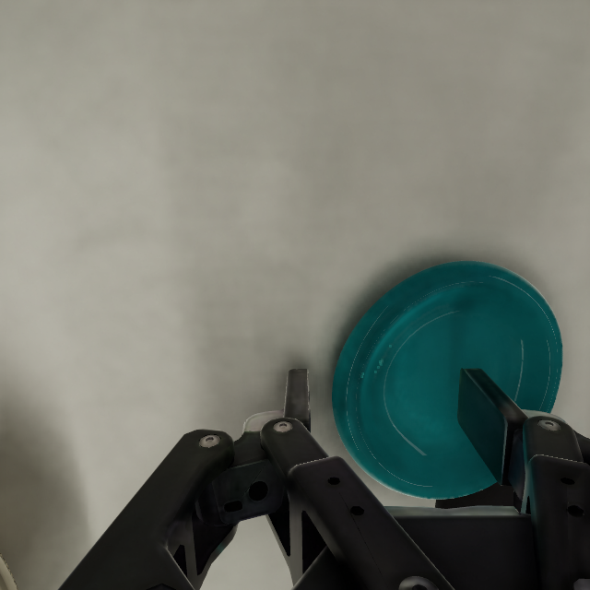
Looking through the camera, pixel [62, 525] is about 15.1 centimeters away.
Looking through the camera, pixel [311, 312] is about 16.0 centimeters away.
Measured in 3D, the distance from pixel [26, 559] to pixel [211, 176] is 13.9 centimeters.
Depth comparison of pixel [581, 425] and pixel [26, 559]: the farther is pixel [581, 425].
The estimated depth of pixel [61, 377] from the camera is 14.0 centimeters.
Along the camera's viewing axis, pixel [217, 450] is 10.8 centimeters out.
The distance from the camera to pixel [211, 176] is 13.9 centimeters.
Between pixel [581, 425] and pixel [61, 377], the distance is 22.4 centimeters.
